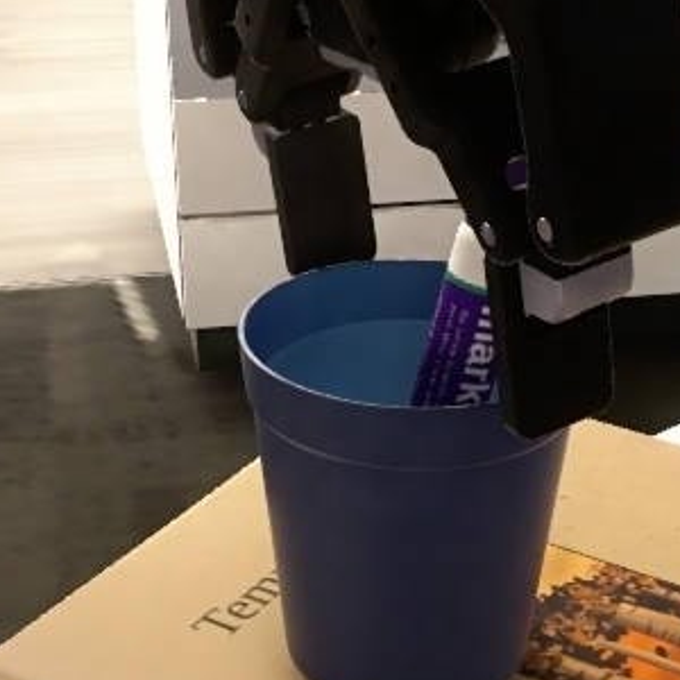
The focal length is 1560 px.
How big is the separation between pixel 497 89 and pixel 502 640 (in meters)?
0.130

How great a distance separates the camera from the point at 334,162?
1.161 feet

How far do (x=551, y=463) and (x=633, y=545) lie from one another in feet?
0.302

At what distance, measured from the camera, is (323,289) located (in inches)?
14.11

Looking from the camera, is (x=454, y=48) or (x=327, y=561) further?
(x=327, y=561)

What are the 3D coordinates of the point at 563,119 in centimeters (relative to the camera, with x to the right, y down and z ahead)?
(3.4, -3.3, 23.4)

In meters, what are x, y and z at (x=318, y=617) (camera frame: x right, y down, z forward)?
(-0.005, 0.060, 0.335)

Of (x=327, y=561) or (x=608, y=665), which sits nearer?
(x=327, y=561)

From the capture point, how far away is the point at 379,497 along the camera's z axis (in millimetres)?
310

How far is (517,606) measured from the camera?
338 millimetres

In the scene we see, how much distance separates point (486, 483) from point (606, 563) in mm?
99

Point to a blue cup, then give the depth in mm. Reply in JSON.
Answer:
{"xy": [436, 495], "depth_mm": 308}

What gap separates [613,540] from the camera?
406 millimetres

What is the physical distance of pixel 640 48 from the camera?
9.34 inches

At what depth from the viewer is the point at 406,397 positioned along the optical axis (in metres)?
0.374

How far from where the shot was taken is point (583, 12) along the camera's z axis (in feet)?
0.758

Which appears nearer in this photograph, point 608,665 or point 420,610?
point 420,610

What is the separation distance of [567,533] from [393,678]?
3.60 inches
